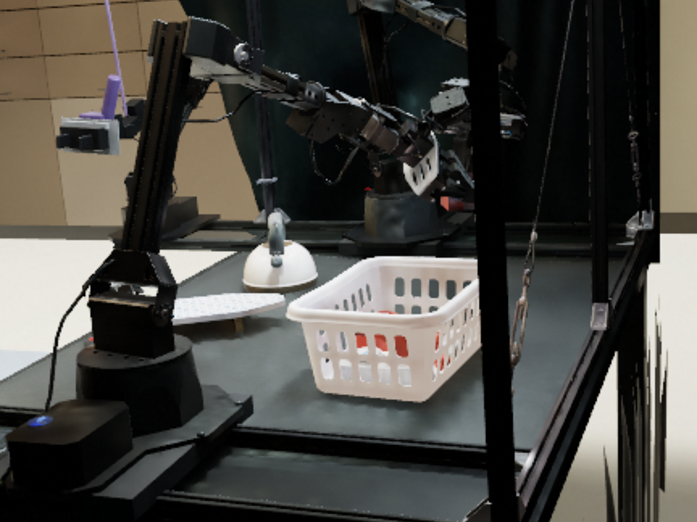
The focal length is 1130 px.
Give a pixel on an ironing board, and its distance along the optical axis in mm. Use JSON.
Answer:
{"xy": [191, 306], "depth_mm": 1655}

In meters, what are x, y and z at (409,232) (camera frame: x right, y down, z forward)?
(0.108, -0.050, 2.011)

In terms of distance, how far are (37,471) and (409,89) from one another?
53.40 inches

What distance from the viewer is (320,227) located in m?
2.27

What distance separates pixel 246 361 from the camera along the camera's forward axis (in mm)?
1507

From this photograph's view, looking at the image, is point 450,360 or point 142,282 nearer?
point 142,282

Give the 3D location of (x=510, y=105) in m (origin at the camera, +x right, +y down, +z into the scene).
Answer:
(0.302, -0.290, 2.099)

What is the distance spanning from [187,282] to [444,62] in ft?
2.28

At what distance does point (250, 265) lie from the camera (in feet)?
6.05

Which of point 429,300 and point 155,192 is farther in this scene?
point 429,300

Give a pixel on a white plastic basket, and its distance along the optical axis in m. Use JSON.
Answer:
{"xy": [420, 335], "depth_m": 1.279}

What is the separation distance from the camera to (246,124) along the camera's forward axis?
7.588 feet

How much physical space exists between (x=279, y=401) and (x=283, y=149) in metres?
1.01

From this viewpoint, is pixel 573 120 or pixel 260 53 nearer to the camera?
pixel 260 53

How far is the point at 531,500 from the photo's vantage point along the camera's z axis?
102.5cm

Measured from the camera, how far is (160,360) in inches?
45.98

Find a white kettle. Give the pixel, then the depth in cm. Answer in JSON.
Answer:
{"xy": [275, 274], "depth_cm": 182.1}

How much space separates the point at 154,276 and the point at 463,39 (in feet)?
2.74

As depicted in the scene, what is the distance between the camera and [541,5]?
2.02 metres

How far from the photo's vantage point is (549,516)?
41.88 inches
